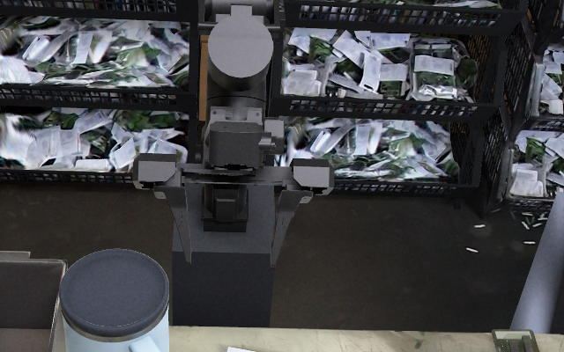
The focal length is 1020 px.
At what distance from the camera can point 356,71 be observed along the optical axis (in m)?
2.685

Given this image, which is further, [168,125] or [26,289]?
[168,125]

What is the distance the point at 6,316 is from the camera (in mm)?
1230

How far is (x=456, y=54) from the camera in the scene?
268.9 centimetres

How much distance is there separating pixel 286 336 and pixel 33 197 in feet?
5.566

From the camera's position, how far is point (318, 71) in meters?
2.646

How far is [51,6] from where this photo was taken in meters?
2.378

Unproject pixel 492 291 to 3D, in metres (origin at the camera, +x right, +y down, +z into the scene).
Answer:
(0.554, 0.306, 2.686)

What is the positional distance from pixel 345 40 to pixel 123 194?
751 millimetres

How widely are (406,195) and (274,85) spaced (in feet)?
1.909

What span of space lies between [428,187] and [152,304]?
1.904 metres

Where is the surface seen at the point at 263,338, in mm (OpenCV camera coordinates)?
(-22, 202, 1265)

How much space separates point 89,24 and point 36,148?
0.381 meters

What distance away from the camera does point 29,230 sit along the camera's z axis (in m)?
2.720

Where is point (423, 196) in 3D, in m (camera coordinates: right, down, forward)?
(0.396, 0.058, 2.851)

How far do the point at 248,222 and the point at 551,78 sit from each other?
144.1 centimetres

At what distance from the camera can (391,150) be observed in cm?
288.7

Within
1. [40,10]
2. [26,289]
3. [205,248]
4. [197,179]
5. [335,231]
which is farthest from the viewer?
[335,231]

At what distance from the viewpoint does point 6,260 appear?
1.172m

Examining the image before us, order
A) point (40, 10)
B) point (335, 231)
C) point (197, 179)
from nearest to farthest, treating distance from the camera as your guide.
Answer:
point (197, 179), point (40, 10), point (335, 231)

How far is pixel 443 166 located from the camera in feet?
9.428

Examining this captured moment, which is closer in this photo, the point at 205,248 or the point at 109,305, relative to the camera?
the point at 109,305

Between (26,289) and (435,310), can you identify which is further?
(435,310)
